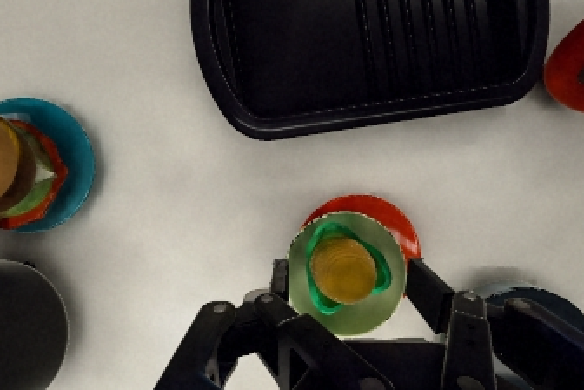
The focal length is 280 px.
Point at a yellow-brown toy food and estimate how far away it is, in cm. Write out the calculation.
Location: (341, 281)
Edge pixels: (323, 223), (358, 300)
Size in the image = √((358 - 323)² + (300 - 223)²) = 85 px
Real size ≈ 4.6 cm
Depth = focal length × real size / size in the image = 280 × 4.6 / 85 = 15.2 cm
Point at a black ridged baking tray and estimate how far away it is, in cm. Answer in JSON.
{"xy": [463, 18], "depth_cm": 22.6}
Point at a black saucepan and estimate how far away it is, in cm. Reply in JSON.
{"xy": [7, 352], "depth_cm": 16.0}
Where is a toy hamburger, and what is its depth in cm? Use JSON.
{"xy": [11, 173], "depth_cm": 16.8}
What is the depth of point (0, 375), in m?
0.157
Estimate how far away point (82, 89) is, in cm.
21.8
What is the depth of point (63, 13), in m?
0.216
